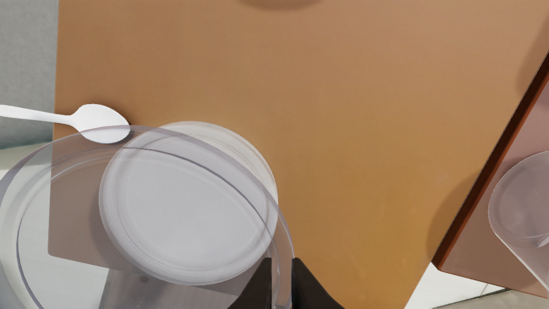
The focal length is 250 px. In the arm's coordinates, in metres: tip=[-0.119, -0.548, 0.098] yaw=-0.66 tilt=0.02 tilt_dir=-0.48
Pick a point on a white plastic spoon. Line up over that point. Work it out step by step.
White plastic spoon: pixel (81, 122)
Spot straight below the gripper: (276, 184)
Gap right in the picture ~ -0.128 m
Gap up in the picture ~ 0.046 m
Picture right, in the arm's axes = (cos(yaw), sin(yaw)) = (cos(-0.66), sin(-0.66)) = (0.790, -0.613)
Picture up, in the arm's axes = (-sin(yaw), cos(yaw)) = (0.613, 0.790)
Move = gap right * picture right + gap up * picture up = -0.128 * (0.790, -0.613) + 0.046 * (0.613, 0.790) = (-0.073, 0.115) m
New position = tip + move = (-0.119, -0.548) + (-0.073, 0.115) = (-0.192, -0.433) m
Length of the move = sqrt((-0.073)**2 + 0.115**2) = 0.136 m
Lined up before the move (within 0.02 m)? 0.136 >= 0.02, so no
